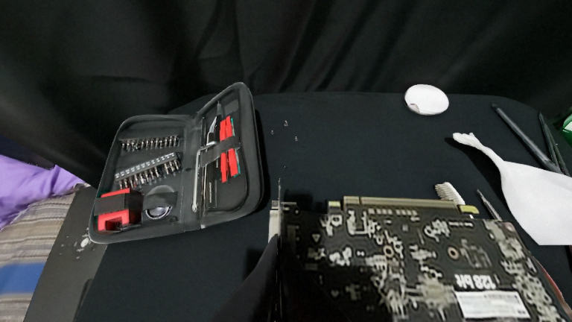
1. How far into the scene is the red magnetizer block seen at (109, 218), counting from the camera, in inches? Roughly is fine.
I'd say 7 inches.
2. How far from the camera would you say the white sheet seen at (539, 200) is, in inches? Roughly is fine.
Looks like 8 inches.
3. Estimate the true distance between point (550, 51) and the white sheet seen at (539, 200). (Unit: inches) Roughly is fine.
Roughly 9 inches.
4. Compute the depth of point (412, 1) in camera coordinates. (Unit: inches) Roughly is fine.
The camera is 8 inches from point (412, 1).
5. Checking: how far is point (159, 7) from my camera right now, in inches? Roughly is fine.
Roughly 8 inches.
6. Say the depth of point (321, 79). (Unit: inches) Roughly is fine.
Somewhere near 11 inches.
